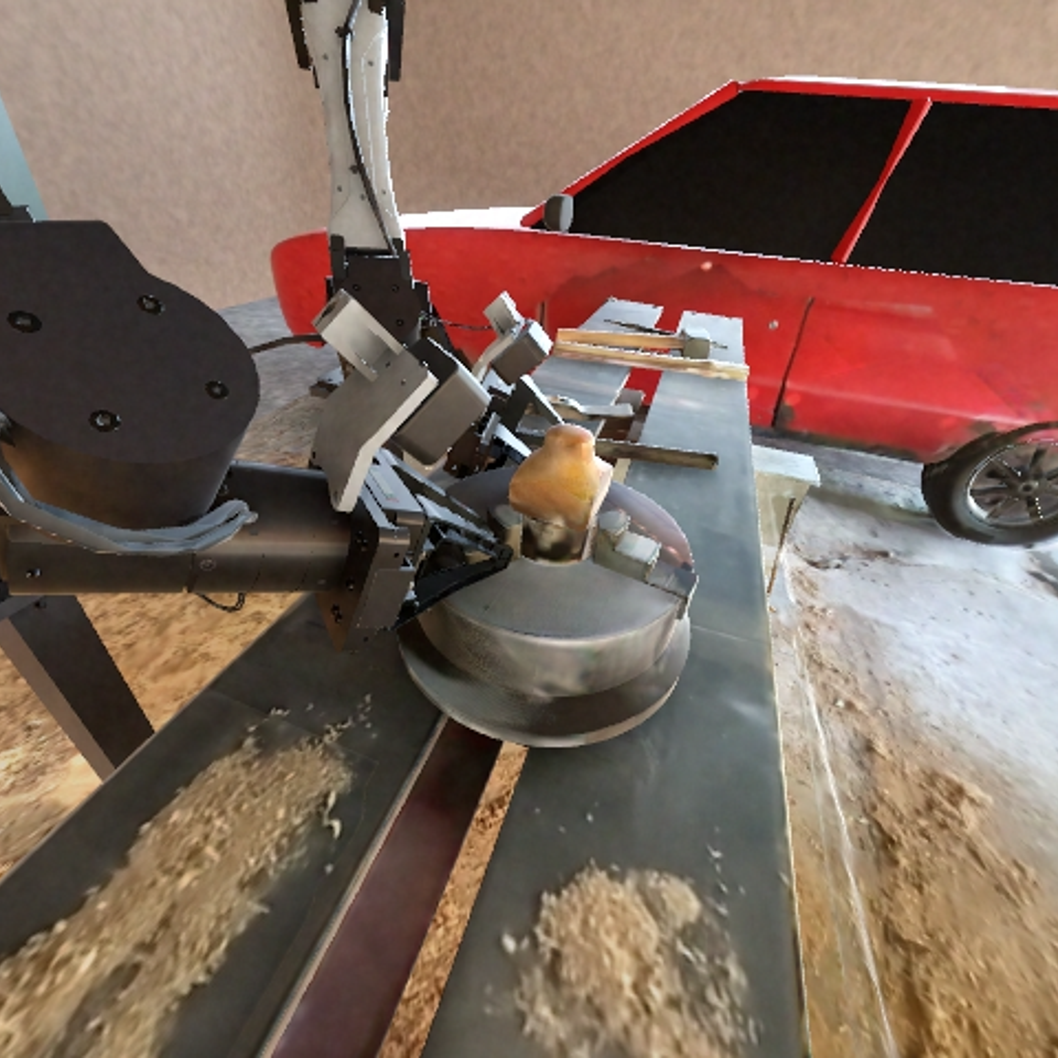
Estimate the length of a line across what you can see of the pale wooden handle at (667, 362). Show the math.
Physical size ≈ 33.4 cm
Opposite edges: (553, 348), (749, 373)
Size in the image = √((749 - 553)² + (373 - 348)²) = 198 px
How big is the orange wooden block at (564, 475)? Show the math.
Physical size ≈ 5.7 cm
Opposite edges: (542, 519), (587, 430)
Size in the image = √((587 - 542)² + (519 - 430)²) = 100 px
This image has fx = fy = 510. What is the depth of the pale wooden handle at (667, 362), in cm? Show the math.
Depth = focal length × physical size / size in the image = 510 × 33.4 / 198 = 86.0 cm
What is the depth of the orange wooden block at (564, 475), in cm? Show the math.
Depth = focal length × physical size / size in the image = 510 × 5.7 / 100 = 29.1 cm
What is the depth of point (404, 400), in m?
0.196
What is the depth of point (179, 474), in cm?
12.8
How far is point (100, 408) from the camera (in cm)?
11.6
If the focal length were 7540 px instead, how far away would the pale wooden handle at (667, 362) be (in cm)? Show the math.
Depth = focal length × physical size / size in the image = 7540 × 33.4 / 198 = 1271.9 cm
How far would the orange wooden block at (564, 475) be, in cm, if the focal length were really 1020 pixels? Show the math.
Depth = focal length × physical size / size in the image = 1020 × 5.7 / 100 = 58.1 cm
